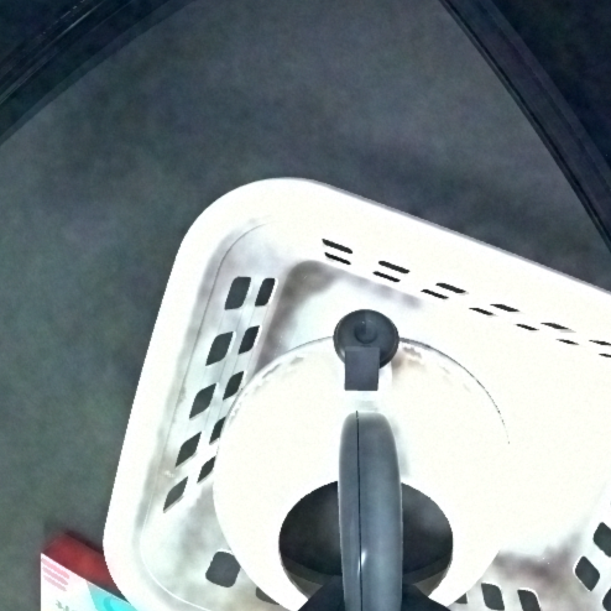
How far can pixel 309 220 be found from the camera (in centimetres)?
16.5

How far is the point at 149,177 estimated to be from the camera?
0.282m

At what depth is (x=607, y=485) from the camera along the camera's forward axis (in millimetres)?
248

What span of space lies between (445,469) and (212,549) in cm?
14.5

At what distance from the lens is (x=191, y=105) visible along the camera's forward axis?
10.86 inches

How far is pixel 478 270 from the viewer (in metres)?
0.155

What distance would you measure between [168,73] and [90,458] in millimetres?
252

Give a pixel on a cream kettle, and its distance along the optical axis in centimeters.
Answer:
(353, 448), 11.1 centimeters

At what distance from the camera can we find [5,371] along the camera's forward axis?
30.7 centimetres

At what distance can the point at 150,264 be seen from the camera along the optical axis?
286 mm

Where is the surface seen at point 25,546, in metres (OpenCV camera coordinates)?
(-0.225, 0.193, 0.321)

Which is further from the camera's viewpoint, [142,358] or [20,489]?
[20,489]

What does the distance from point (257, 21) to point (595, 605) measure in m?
0.402

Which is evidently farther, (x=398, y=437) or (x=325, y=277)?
(x=325, y=277)

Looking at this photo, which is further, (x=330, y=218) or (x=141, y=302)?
(x=141, y=302)

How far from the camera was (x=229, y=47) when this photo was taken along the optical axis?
27.0cm

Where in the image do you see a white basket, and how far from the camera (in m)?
(563, 388), 0.258 m

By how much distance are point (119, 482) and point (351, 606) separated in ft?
0.391

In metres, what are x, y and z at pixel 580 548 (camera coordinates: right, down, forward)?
(0.163, 0.157, 0.249)
